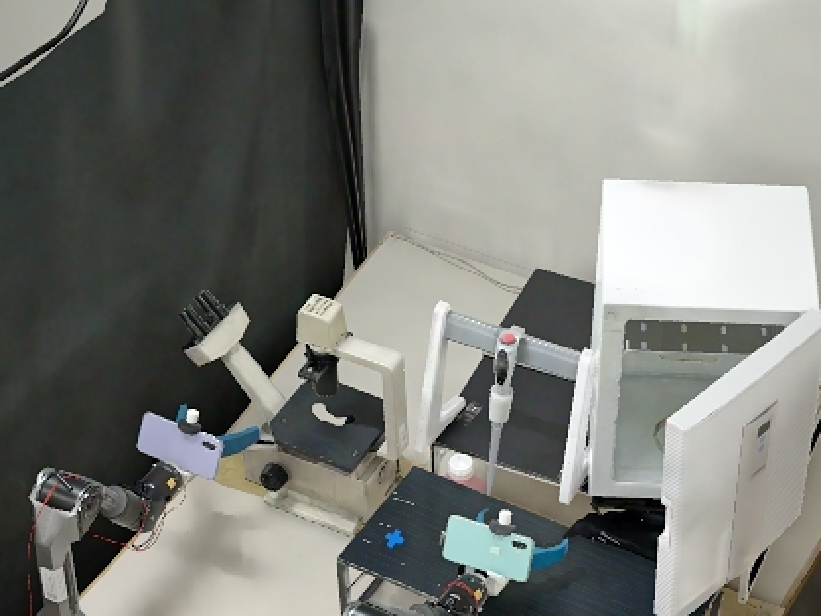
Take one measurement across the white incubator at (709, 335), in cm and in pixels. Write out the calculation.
True size ≈ 69.3 cm
Opposite edges: (699, 605), (715, 184)
Apparent size = √((715 − 699)² + (605 − 184)²) = 421 px
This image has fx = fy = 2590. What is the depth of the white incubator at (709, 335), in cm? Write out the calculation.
Depth = focal length × true size / apparent size = 2590 × 69.3 / 421 = 426.3 cm
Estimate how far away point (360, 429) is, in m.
4.484
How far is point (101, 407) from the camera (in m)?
4.548
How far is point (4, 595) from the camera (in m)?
4.488
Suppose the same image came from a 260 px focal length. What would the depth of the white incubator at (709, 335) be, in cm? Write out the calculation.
Depth = focal length × true size / apparent size = 260 × 69.3 / 421 = 42.8 cm
